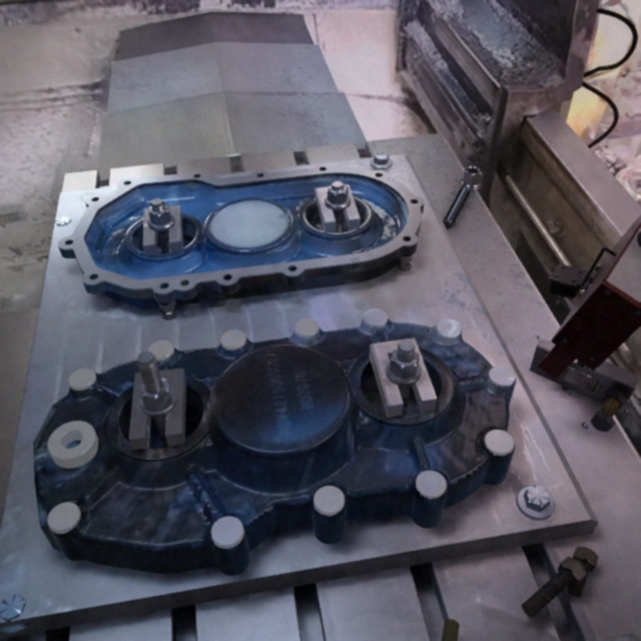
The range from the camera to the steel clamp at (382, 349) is 61.6 cm.
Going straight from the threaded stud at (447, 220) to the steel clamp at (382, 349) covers 34.5 cm.
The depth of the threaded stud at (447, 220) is 90.1 cm.
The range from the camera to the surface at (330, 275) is 78.1 cm.
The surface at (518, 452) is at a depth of 62.5 cm.
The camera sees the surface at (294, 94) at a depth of 145.4 cm.
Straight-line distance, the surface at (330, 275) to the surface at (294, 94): 80.2 cm.
